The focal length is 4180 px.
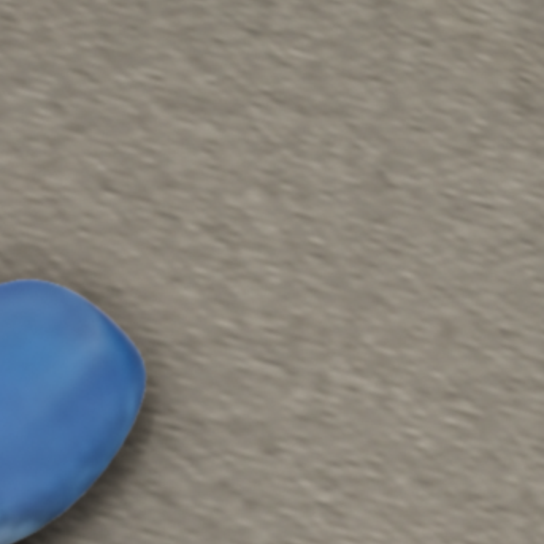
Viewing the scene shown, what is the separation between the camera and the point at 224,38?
571mm

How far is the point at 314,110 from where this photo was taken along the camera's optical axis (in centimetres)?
56.7

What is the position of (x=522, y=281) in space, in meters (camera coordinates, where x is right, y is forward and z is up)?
(0.033, 0.558, -0.001)

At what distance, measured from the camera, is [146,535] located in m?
0.52

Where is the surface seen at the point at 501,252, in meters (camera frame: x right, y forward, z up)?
(0.031, 0.560, 0.003)

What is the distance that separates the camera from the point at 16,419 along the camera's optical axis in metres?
0.52

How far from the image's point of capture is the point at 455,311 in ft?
1.81

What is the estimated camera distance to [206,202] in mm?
555

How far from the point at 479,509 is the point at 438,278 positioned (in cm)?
3.6

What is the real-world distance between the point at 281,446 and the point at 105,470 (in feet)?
0.08

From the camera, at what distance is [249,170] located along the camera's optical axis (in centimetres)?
55.9

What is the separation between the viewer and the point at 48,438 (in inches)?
20.28

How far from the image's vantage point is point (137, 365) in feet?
1.73

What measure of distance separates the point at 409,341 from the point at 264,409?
0.02m

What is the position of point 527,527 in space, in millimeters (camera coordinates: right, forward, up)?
(33, 536, -33)

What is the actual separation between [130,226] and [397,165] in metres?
0.04
